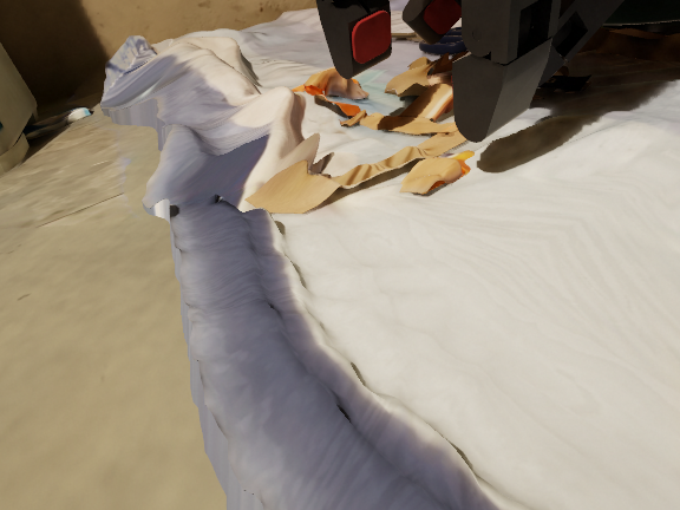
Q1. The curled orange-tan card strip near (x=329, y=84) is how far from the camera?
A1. 46 centimeters

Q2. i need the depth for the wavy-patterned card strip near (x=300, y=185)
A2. 33 centimeters

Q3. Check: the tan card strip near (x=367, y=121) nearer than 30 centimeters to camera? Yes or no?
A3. No

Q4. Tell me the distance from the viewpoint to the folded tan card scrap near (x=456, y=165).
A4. 31 centimeters

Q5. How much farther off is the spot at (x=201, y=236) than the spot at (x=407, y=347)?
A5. 11 centimeters

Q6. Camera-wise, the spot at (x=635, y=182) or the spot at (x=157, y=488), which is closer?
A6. The spot at (x=157, y=488)

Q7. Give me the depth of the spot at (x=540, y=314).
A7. 20 centimeters

